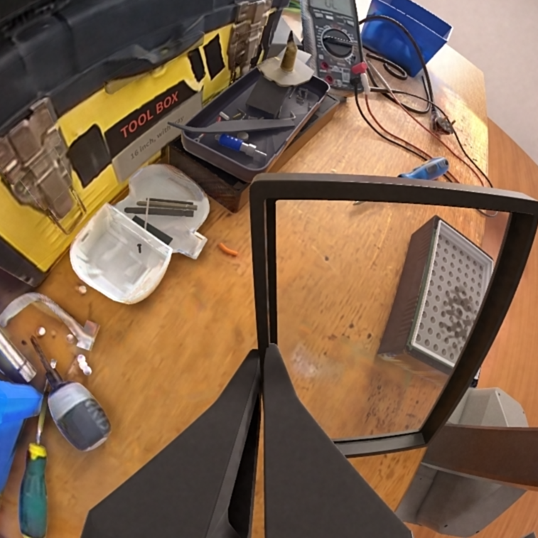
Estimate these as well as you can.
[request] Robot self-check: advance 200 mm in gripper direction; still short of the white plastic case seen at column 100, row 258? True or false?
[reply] false
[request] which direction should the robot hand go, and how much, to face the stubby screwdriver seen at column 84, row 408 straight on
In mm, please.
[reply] left 124 mm, down 78 mm
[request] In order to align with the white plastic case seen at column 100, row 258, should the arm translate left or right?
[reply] left
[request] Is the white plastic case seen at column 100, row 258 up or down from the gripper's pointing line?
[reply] down
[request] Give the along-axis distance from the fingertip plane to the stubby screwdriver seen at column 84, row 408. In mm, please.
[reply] approx. 14 mm
